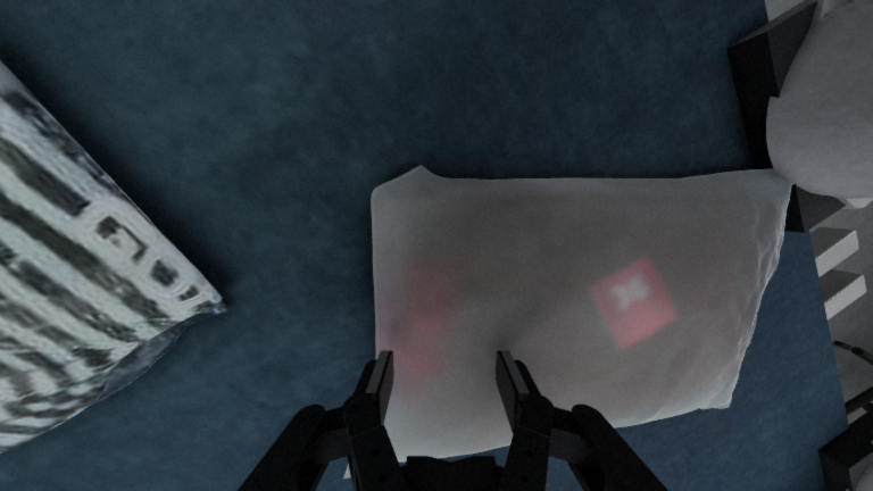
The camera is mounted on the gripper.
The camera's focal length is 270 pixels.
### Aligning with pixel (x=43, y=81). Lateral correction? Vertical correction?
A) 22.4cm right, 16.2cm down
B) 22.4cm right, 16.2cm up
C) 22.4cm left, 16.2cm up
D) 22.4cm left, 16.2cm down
C

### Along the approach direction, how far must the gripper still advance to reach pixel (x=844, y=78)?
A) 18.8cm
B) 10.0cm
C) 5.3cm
C

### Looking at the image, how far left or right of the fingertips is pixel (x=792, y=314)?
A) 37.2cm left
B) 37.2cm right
B

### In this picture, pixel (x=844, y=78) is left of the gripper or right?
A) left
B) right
B

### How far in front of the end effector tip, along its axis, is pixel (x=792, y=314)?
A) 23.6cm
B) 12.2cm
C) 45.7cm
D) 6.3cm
B

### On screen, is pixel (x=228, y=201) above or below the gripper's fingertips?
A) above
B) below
A

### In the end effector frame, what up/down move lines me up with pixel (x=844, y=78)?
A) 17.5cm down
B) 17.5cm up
B

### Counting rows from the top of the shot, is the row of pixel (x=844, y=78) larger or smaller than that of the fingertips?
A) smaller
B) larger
A

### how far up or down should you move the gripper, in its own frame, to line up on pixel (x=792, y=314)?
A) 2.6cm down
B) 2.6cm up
A

